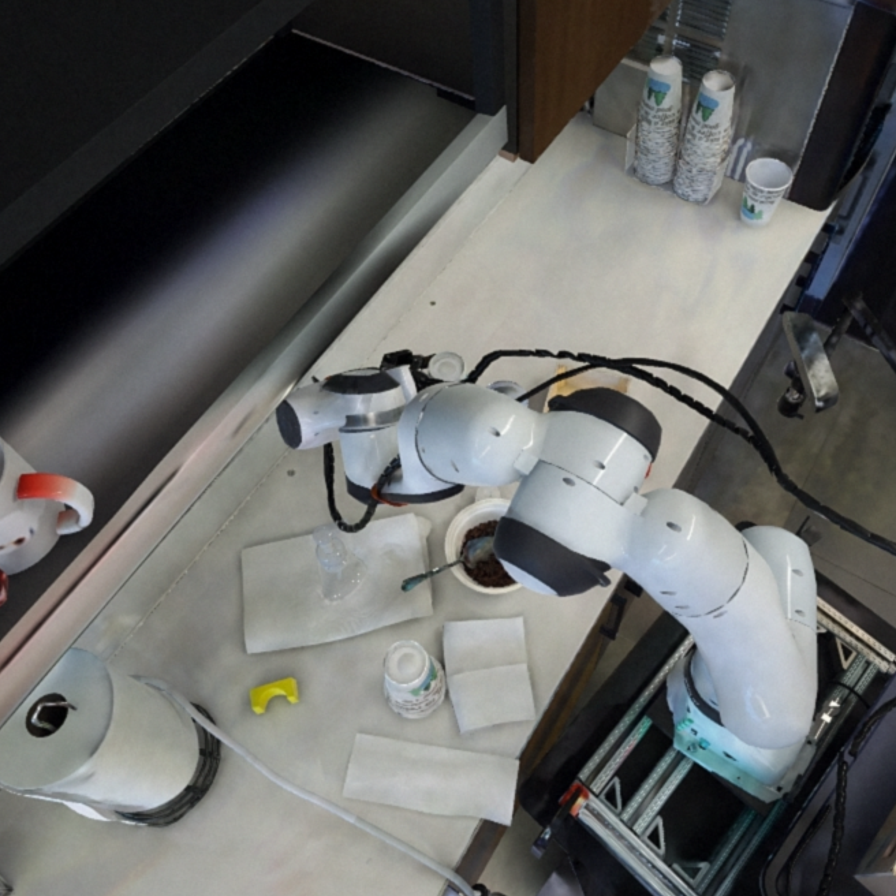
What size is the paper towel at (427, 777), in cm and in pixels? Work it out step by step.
Actual size ≈ 23.5 cm
Edge pixels: (348, 765), (514, 792)
Size in pixels = sqrt((514 - 348)^2 + (792 - 765)^2) = 168 px
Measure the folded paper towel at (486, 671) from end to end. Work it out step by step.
Actual size ≈ 15.4 cm
Edge pixels: (480, 620), (494, 725)
Size in pixels = sqrt((494 - 480)^2 + (725 - 620)^2) = 106 px
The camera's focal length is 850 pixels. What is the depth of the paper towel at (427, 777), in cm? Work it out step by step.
Depth = focal length * actual size / size in pixels = 850 * 23.5 / 168 = 118.9 cm
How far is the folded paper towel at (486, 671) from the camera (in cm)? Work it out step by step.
Depth = focal length * actual size / size in pixels = 850 * 15.4 / 106 = 123.5 cm
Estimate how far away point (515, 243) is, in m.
1.72
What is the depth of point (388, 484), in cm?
106.8
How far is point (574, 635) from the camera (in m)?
1.28
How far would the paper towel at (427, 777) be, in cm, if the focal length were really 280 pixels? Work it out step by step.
Depth = focal length * actual size / size in pixels = 280 * 23.5 / 168 = 39.2 cm
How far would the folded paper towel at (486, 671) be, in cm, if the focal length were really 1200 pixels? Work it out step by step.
Depth = focal length * actual size / size in pixels = 1200 * 15.4 / 106 = 174.3 cm
